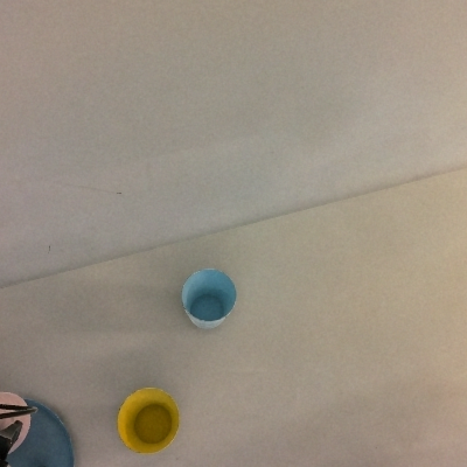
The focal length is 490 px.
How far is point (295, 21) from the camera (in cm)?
42.7
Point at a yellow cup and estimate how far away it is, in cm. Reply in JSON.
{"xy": [146, 434], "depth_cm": 65.4}
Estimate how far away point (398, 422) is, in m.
0.696
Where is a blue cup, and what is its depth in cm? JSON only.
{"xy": [202, 299], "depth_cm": 73.9}
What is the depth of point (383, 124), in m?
0.646
